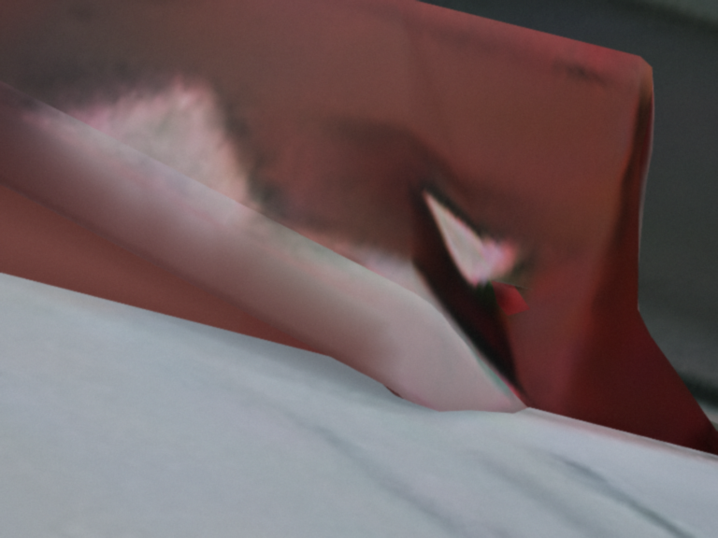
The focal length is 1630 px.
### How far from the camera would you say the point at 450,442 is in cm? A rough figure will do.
Somewhere near 25 centimetres.

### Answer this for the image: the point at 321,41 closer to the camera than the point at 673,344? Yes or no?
Yes

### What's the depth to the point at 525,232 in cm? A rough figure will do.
The point at 525,232 sits about 28 centimetres away.

